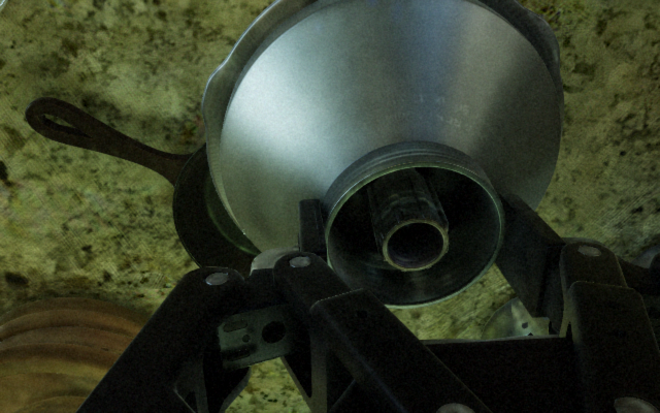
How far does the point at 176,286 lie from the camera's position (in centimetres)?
11.1

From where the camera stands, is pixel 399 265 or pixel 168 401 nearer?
pixel 168 401

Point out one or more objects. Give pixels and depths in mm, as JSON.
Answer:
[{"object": "brown plate", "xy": [107, 325], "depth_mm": 427}]

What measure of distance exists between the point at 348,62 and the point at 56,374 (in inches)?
14.19

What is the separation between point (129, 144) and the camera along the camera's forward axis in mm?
342

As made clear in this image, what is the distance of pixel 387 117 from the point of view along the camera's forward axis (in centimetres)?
15.5

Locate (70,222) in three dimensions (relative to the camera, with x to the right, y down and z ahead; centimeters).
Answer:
(-20.1, 1.2, 41.1)

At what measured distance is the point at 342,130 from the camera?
6.20 inches

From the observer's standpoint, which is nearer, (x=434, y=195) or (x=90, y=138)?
(x=434, y=195)

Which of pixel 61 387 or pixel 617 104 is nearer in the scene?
pixel 617 104

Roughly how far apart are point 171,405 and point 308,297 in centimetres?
3.5

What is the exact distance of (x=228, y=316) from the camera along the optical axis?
109mm

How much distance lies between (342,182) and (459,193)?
0.166 feet

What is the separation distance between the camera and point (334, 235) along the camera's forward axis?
181 mm

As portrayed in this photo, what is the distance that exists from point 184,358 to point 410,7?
0.121 meters

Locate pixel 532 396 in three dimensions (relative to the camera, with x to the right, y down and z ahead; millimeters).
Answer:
(32, 30, 85)

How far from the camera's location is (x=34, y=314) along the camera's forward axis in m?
0.430

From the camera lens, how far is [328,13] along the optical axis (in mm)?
163
